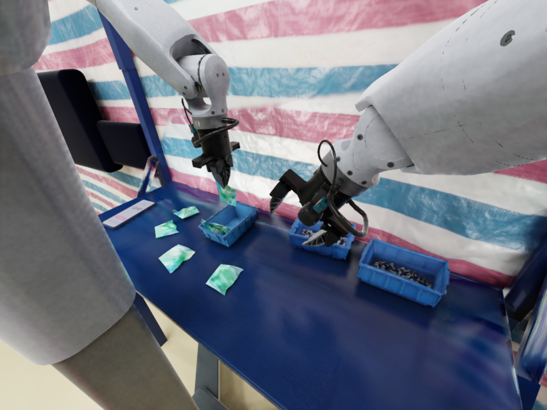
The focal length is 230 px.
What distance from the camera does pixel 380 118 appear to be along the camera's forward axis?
0.24 metres

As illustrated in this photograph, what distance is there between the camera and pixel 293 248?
59.0cm

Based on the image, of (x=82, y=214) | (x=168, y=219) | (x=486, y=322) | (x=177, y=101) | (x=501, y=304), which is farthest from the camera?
(x=177, y=101)

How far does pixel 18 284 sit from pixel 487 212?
0.66 metres

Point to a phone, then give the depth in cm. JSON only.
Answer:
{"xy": [117, 221], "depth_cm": 74.4}

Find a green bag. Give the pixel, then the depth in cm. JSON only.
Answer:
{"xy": [227, 275], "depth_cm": 51.6}

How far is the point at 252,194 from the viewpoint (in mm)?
769

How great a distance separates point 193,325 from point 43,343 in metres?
0.23

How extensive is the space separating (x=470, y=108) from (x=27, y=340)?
1.375 feet

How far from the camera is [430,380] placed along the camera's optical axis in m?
0.34

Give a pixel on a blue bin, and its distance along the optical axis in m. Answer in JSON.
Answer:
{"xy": [434, 265], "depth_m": 0.473}

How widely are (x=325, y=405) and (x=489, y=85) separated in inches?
15.59

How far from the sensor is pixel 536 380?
36.4cm

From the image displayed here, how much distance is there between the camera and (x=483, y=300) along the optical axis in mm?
436

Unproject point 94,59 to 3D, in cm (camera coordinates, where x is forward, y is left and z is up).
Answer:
(93.3, 71.7, 58.5)

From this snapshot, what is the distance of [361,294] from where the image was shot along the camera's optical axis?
0.46m

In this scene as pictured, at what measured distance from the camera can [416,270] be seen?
495 mm

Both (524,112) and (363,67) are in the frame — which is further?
(363,67)

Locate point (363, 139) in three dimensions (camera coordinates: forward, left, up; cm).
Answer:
(25.5, -9.8, 7.2)

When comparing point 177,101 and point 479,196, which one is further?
point 177,101
